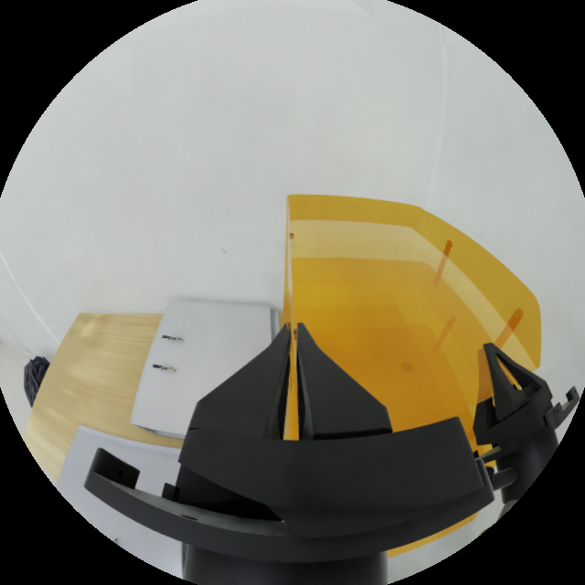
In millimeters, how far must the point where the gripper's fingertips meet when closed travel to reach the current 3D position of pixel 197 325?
428

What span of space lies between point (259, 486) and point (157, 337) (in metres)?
0.504

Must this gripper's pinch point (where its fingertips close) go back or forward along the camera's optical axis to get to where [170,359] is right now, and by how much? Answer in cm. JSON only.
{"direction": "forward", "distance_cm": 27.1}

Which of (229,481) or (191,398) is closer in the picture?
(229,481)

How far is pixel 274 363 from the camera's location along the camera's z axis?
0.068 meters

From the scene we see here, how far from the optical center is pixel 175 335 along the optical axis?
437 mm

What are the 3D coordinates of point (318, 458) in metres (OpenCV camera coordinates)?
(0.005, 0.034, 0.034)

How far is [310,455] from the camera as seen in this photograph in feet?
0.113

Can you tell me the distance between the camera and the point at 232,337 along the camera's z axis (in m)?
0.469

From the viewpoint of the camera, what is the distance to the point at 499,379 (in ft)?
0.315

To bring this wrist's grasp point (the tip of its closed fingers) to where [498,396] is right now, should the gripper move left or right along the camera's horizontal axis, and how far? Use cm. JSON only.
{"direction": "right", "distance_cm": 15.2}

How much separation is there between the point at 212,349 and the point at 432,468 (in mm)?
464

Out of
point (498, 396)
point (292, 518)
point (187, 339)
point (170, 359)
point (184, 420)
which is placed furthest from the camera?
point (187, 339)

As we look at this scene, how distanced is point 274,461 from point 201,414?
0.020 metres

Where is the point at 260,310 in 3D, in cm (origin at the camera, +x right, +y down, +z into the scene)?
(-8.3, 4.7, 55.2)

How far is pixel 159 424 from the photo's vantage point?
28.0 cm

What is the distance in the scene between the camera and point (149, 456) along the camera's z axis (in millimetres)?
258

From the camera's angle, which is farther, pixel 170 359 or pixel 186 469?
pixel 170 359

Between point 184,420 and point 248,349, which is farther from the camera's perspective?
point 248,349

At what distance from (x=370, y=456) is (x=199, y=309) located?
547 mm

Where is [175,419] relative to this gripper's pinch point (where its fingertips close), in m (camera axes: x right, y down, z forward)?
(-0.214, 0.210, 0.180)

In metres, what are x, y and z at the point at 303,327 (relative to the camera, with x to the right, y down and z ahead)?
(0.005, 0.018, 0.104)

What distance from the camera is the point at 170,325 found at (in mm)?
455

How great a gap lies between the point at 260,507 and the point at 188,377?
0.384m

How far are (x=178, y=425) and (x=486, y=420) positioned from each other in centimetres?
43.0

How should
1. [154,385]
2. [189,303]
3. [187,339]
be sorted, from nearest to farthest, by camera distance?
[154,385], [187,339], [189,303]

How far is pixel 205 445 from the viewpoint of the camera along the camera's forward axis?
1.36 inches
